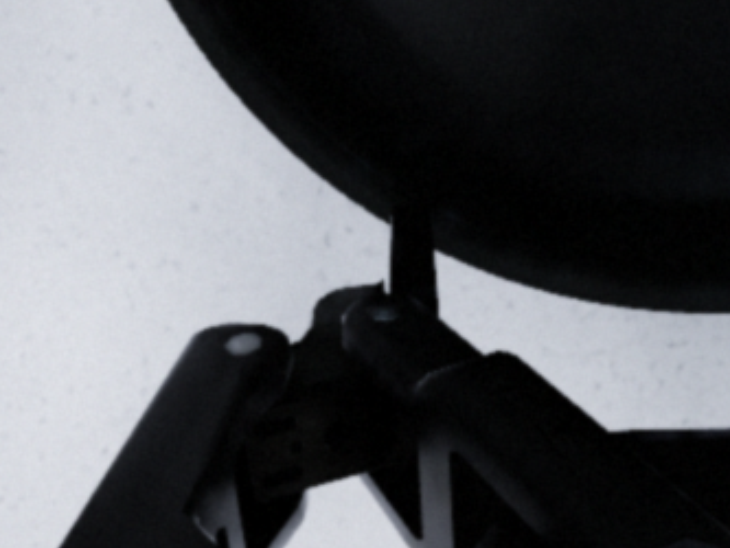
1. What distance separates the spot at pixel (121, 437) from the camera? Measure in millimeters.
300 millimetres
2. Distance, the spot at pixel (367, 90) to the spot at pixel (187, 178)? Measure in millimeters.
62 millimetres
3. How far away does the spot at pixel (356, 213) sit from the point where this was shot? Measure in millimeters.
272 millimetres
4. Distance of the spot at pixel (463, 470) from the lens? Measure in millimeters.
102 millimetres
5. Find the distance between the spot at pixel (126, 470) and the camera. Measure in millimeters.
97 millimetres
